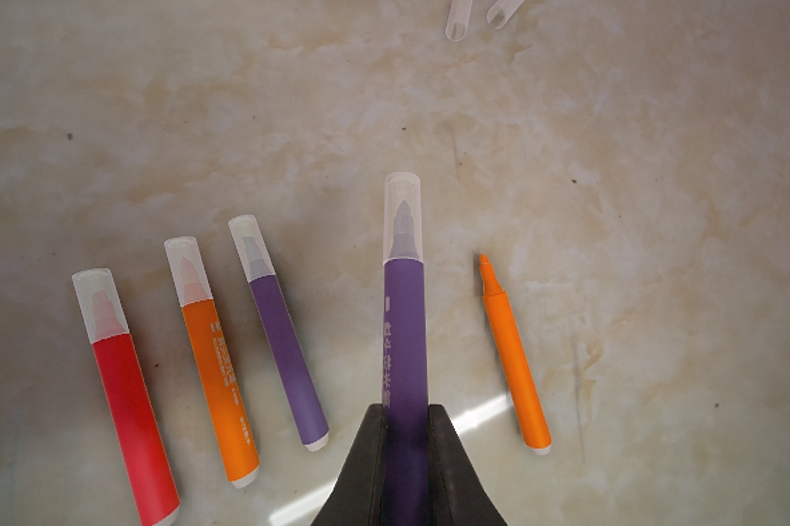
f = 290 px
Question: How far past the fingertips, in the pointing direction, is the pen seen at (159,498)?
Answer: 14 mm.

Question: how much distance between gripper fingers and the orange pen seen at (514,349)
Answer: 107 mm.

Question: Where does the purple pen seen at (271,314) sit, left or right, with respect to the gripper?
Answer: Left.

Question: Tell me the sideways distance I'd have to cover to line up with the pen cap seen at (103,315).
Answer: Left: 153 mm.

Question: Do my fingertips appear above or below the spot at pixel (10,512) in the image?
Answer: Above.

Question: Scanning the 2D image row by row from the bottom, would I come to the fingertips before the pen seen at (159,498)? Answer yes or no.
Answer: No.

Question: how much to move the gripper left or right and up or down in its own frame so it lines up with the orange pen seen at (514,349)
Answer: Right: 68 mm, down: 35 mm.

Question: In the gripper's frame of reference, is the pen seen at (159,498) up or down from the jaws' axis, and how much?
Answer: Down: 78 mm.

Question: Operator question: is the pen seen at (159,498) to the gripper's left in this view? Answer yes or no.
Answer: Yes.

